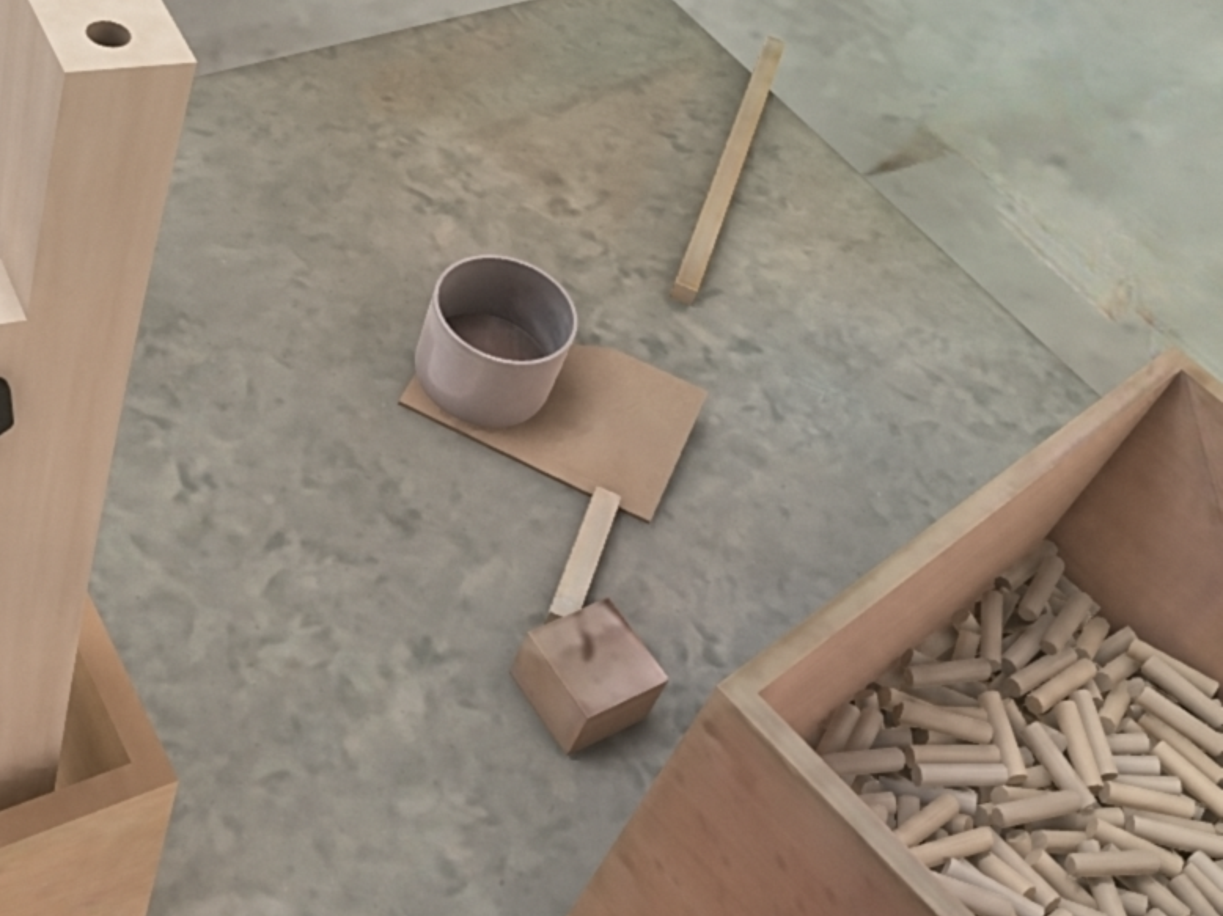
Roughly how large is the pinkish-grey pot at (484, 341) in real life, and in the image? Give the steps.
Actual size ≈ 9.6 cm
Edge pixels: (467, 422), (521, 261)
Size in the image = sqrt((521 - 467)^2 + (422 - 261)^2) = 170 px
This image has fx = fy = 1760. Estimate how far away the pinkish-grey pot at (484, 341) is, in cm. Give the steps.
Distance = focal length * actual size / size in the image = 1760 * 9.6 / 170 = 99.4 cm
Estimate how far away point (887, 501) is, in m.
1.000
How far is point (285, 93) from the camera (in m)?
1.124
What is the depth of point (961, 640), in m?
0.806
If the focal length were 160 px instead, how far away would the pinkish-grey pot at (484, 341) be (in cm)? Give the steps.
Distance = focal length * actual size / size in the image = 160 * 9.6 / 170 = 9.0 cm
